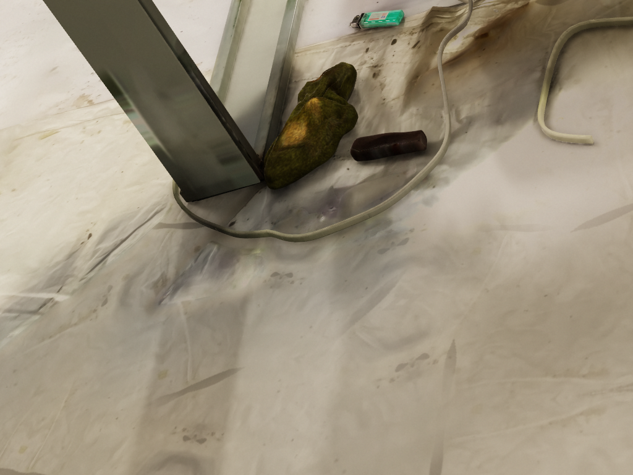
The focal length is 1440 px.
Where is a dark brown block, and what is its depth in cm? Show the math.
Position in the image: (408, 144)
Edge pixels: (349, 151), (426, 138)
Apparent size = √((426 - 349)² + (151 - 138)²) = 78 px
True size ≈ 10.2 cm
Distance from the camera = focal length · true size / apparent size = 1440 · 10.2 / 78 = 188.3 cm
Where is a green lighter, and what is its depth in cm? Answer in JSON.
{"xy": [365, 20], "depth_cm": 203.9}
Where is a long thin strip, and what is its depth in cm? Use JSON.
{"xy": [298, 237], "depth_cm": 178.2}
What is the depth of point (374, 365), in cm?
158.4
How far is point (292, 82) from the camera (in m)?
2.04
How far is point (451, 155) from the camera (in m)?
1.76
